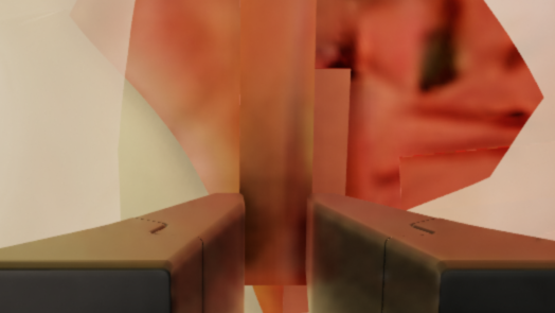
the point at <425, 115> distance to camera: 9.6 inches
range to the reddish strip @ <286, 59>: 7.5 inches
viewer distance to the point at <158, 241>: 5.6 inches
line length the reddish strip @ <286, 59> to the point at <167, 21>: 2.0 inches
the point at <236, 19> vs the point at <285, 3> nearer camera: The point at <285, 3>
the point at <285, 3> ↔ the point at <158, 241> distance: 2.2 inches
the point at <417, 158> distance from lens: 9.5 inches
